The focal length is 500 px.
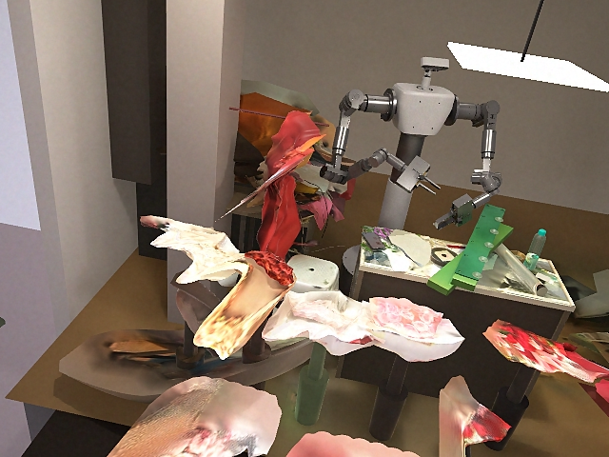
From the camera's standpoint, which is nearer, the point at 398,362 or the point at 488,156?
the point at 398,362

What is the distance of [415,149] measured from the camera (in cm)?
279.3

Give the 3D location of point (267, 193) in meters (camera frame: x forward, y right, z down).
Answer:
(2.399, -0.176, -0.167)

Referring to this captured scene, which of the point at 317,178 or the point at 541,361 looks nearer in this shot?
the point at 541,361

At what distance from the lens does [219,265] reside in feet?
6.77

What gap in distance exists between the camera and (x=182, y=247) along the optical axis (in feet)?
6.93

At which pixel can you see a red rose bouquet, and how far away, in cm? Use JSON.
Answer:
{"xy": [239, 316], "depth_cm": 194.4}

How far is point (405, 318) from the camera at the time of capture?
221.2 centimetres

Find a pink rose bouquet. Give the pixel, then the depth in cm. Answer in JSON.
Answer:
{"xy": [402, 320], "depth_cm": 220.1}

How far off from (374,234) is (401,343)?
709 mm

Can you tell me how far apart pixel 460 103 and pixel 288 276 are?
1.45 meters

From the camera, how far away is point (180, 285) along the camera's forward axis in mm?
2264

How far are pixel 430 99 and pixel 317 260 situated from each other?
1041mm

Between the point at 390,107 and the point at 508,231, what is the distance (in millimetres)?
907

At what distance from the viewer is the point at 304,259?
269.2 centimetres

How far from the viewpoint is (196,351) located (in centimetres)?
240.5

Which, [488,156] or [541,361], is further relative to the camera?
[488,156]

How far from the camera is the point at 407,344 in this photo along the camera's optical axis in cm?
203.5

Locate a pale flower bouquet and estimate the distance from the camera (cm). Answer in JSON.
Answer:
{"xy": [332, 313], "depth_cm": 215.9}

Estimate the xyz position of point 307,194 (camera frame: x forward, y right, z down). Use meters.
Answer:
(2.950, 0.020, -0.200)
